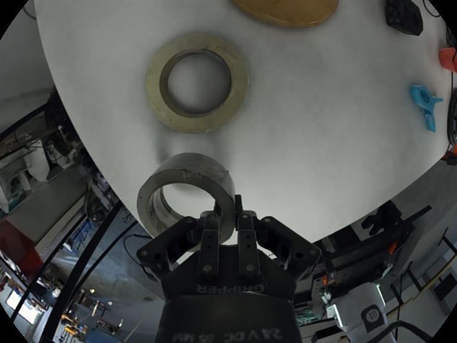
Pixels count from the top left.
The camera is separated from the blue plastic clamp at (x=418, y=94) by 17cm.
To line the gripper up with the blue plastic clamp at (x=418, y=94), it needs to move 33cm to the right.
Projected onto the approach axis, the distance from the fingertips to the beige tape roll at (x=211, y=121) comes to 3cm.
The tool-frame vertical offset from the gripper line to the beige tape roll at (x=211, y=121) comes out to 8cm up.
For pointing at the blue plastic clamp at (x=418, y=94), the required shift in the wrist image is up.
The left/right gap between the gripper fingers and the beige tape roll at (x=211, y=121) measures 2cm to the left.
